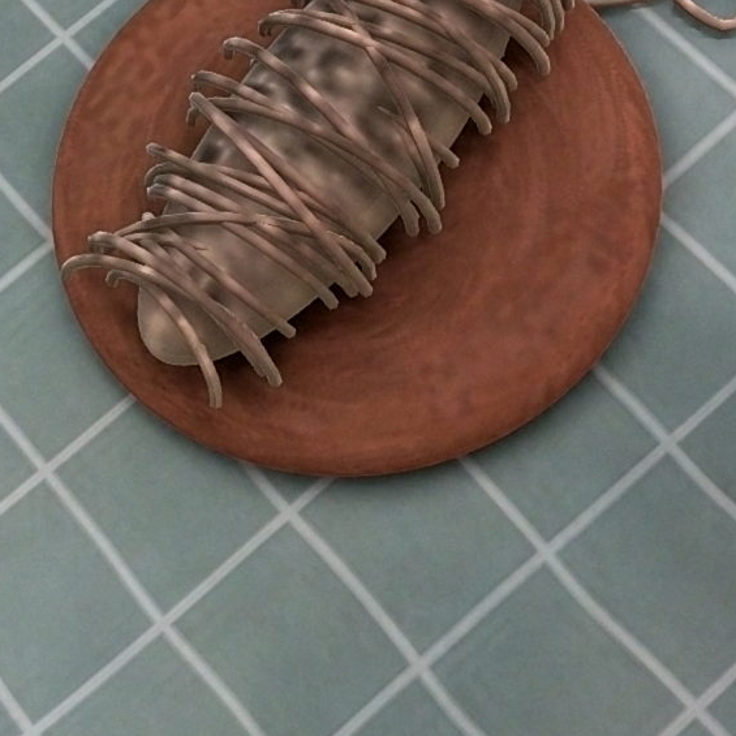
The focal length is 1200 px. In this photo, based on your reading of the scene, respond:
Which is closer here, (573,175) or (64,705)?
(64,705)

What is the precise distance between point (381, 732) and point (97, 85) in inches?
7.02

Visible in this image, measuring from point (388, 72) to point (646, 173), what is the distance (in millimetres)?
69

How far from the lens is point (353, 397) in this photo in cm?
28.2

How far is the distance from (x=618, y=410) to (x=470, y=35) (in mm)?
95

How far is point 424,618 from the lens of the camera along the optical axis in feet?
0.896

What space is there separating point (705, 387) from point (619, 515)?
3.7cm

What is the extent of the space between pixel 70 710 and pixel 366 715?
0.068m

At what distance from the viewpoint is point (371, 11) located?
0.931 ft

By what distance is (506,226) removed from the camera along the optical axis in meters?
0.293

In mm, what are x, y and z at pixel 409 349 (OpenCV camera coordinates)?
(10, -4, 285)

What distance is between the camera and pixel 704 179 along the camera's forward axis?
0.990ft

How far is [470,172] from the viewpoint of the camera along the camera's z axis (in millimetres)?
298

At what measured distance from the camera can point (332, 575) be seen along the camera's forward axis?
278mm

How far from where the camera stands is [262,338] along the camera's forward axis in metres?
0.289

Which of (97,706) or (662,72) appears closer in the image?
(97,706)

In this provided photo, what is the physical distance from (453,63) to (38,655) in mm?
168

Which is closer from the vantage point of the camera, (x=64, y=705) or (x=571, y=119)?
(x=64, y=705)

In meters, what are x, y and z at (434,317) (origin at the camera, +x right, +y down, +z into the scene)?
(0.016, -0.012, 0.287)

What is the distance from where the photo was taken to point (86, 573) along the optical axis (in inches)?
11.08

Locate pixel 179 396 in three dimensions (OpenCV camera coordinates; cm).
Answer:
(-4.5, 0.7, 28.6)
